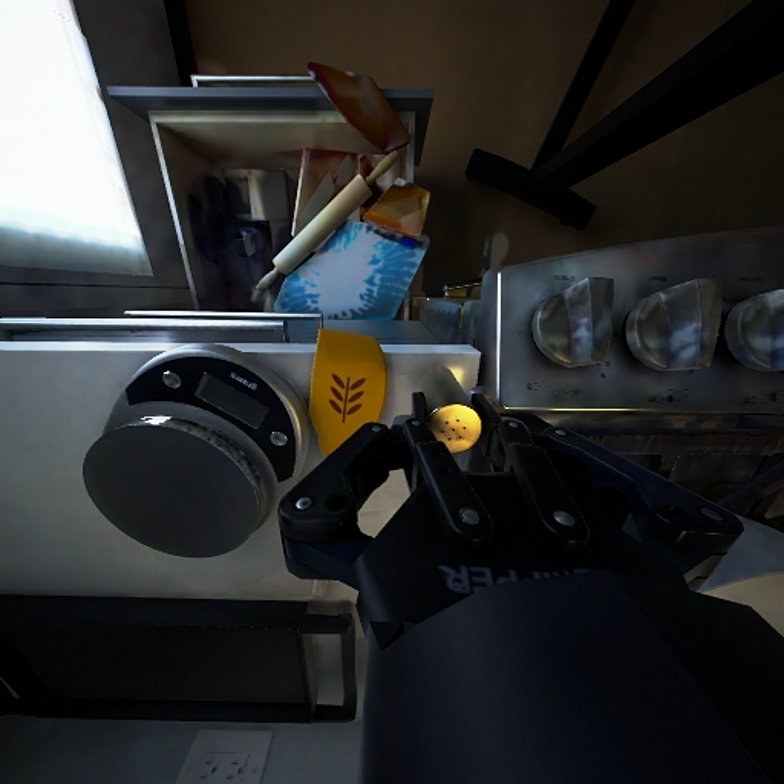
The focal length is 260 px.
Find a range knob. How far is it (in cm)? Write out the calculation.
Pixel: (584, 307)
Endpoints: (572, 284), (572, 365)
Size in the image = 365 − 284 = 81 px
Actual size ≈ 5.3 cm
Depth = focal length × actual size ÷ size in the image = 260 × 5.3 ÷ 81 = 17.0 cm
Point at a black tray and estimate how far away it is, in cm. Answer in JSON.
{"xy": [126, 662], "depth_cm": 34.9}
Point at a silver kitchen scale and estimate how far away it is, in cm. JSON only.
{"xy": [205, 434], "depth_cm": 20.4}
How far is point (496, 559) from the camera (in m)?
0.065
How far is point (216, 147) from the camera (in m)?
0.702
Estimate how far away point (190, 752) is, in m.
0.404
